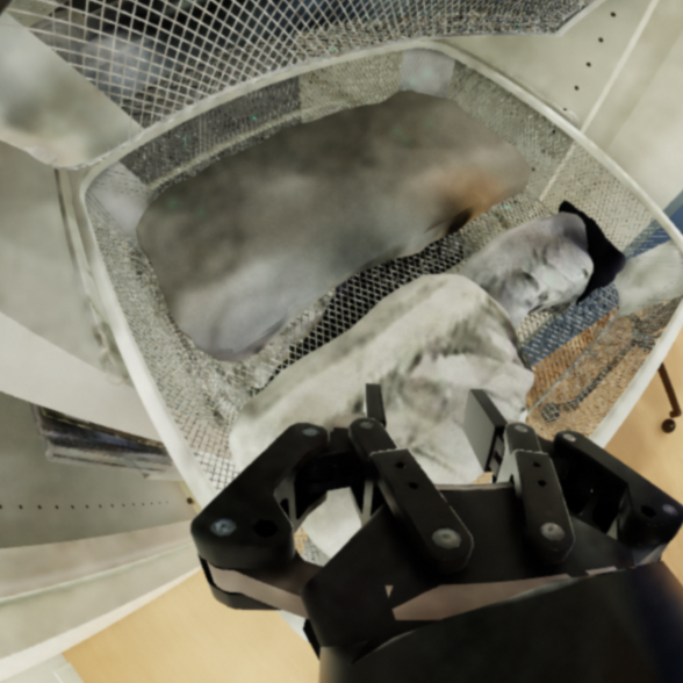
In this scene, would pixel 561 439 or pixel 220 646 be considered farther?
pixel 220 646

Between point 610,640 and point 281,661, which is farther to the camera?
point 281,661

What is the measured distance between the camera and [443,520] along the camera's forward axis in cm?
6.9

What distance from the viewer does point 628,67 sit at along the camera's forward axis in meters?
0.210

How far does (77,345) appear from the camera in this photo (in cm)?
15.3

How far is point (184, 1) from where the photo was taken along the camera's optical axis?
3.51 inches

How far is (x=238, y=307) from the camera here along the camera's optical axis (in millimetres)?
253

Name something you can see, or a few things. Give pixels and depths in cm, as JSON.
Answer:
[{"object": "dark washing", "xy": [361, 215], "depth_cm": 28.2}, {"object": "white closet panel", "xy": [80, 617], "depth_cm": 19.7}, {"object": "grey socks", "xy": [554, 252], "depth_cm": 26.5}, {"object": "thin dark slab", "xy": [49, 431], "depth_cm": 24.9}, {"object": "wire basket drawer", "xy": [653, 286], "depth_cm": 27.0}]

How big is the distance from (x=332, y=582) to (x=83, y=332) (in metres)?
0.187

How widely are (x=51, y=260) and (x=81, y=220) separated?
7.6 cm

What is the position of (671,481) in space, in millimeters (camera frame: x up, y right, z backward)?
(-388, 970, -694)

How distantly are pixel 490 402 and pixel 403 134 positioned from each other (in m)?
0.303

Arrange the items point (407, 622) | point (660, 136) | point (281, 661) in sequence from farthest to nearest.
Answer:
point (281, 661) > point (660, 136) > point (407, 622)

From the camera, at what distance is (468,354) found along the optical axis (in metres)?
0.218

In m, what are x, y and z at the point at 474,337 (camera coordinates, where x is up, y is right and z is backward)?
(0.003, 0.084, -0.221)

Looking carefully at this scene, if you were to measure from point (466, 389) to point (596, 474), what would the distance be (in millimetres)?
114

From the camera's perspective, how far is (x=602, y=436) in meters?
0.165

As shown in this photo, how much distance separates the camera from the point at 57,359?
13.6 centimetres
